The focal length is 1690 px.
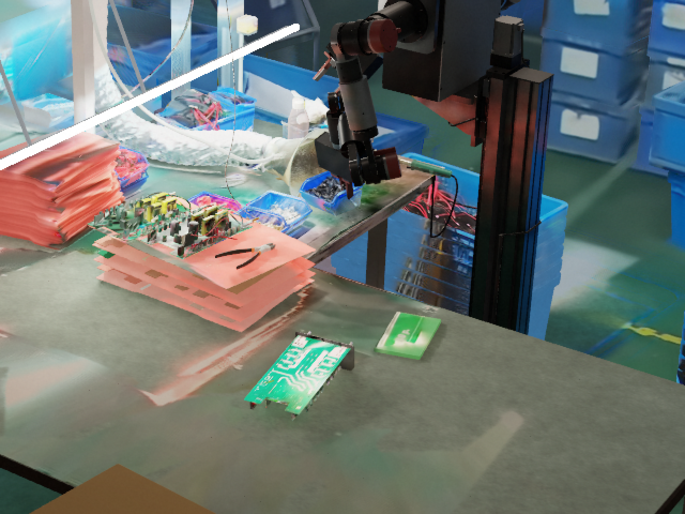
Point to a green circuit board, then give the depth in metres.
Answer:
(301, 380), 3.532 metres

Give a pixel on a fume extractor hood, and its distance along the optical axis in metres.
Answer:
[285, 161], 4.427 metres

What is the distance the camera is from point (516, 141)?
13.402ft

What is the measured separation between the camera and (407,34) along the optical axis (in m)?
3.91

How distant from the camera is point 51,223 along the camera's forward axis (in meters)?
4.13

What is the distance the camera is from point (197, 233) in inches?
153.60

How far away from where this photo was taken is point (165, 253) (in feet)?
12.58

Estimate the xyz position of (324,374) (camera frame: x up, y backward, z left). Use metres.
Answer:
(-0.246, -3.551, 0.037)

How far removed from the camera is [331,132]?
420.0cm

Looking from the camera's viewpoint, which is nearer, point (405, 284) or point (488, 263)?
point (488, 263)

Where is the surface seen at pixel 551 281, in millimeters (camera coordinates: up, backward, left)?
(-72, -5030, -622)

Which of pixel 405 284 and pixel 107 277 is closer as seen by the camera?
pixel 107 277

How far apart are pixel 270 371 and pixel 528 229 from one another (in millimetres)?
924

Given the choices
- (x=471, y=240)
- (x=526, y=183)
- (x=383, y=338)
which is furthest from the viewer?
(x=471, y=240)

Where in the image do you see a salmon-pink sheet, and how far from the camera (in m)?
[262,233], 3.973 m

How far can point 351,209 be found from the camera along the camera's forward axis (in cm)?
439.5

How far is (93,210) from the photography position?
4.24 m

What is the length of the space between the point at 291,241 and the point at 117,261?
413 millimetres

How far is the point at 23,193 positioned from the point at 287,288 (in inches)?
28.73

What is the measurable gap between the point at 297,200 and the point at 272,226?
13.7 cm
